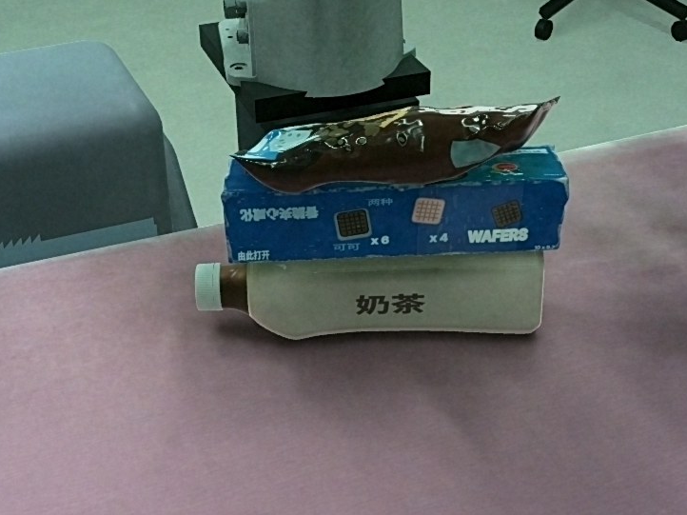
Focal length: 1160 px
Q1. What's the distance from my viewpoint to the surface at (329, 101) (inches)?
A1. 41.7

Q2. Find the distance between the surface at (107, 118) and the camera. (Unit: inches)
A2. 39.4

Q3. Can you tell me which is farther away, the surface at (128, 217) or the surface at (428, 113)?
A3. surface at (128, 217)

